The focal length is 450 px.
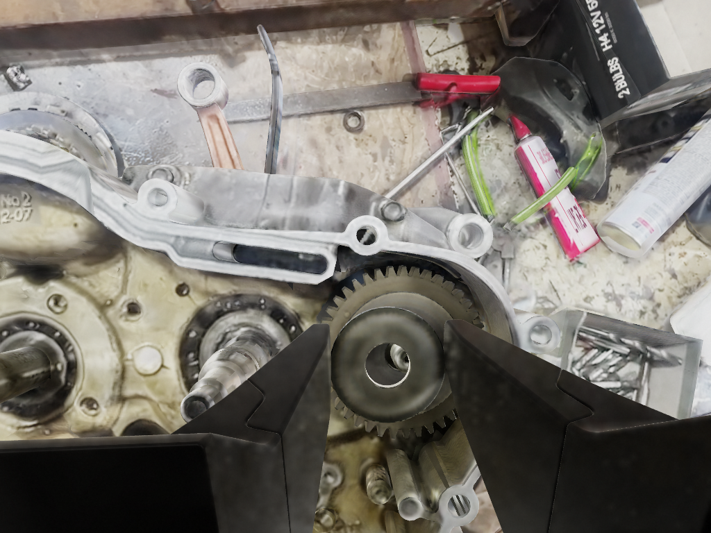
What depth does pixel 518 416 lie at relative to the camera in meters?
0.07

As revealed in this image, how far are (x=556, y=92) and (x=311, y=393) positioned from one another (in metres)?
0.35

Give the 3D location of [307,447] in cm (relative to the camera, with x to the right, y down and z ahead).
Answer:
(-0.8, 3.1, 7.6)

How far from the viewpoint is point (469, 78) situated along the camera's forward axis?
354 mm

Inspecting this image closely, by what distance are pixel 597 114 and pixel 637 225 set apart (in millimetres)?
93

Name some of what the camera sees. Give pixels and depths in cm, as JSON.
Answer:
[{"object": "white spray can", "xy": [640, 220], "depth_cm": 35.1}, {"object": "dark curved cover", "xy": [534, 82], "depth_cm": 35.1}]

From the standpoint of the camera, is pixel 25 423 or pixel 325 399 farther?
pixel 25 423

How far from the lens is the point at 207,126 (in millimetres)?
201

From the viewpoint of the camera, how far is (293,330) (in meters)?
0.17

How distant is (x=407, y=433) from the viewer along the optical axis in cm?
15.4

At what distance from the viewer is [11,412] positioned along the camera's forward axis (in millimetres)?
161

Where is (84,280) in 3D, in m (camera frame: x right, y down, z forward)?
(-0.100, 0.005, 0.164)

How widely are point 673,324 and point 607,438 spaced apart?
1.311 ft

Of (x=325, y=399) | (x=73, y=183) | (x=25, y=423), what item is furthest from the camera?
(x=25, y=423)

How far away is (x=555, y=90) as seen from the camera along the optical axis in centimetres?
34.7

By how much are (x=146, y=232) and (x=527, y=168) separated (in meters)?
0.33

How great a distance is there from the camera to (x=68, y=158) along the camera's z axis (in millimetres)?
131

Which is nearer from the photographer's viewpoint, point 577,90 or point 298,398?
point 298,398
